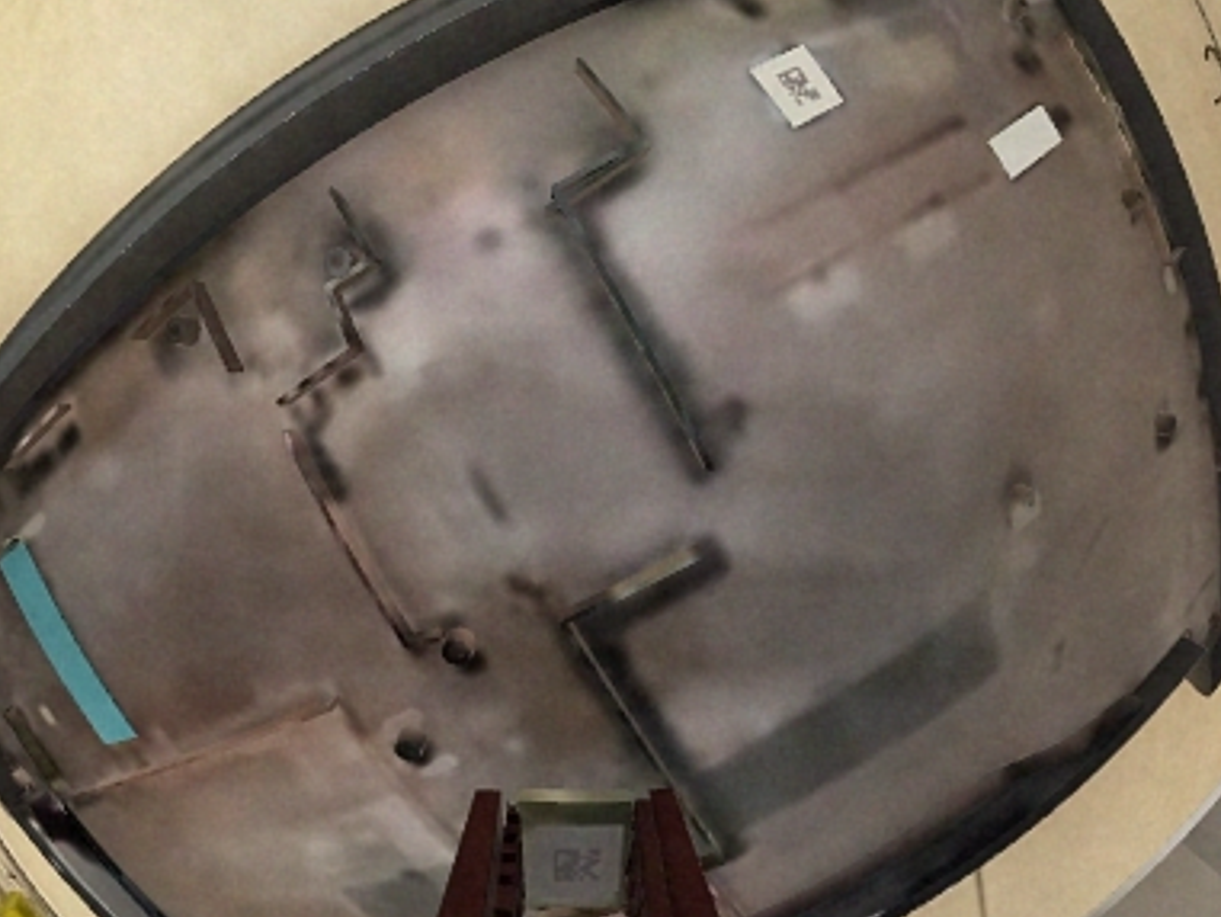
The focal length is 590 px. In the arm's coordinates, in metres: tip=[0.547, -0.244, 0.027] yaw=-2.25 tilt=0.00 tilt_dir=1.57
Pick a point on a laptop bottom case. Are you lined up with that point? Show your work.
Laptop bottom case: pixel (639, 270)
Where the gripper would land: (572, 748)
Offset right in the picture ≈ 0.011 m
Offset up in the picture ≈ 0.087 m
Picture right, in the arm's axes = (cos(yaw), sin(yaw)) = (cos(-2.25), sin(-2.25)) = (-0.628, -0.778)
Picture up, in the arm's axes = (-sin(yaw), cos(yaw)) = (0.778, -0.628)
Move = offset right × picture right + offset up × picture up = 0.011 × (-0.628, -0.778) + 0.087 × (0.778, -0.628) = (0.061, -0.063) m
Target = tip + move = (0.547, -0.244) + (0.061, -0.063) = (0.608, -0.307) m
Length of the move = √(0.061² + (-0.063)²) = 0.088 m
Lined up (within 0.02 m)? 0.088 ≥ 0.02, so no
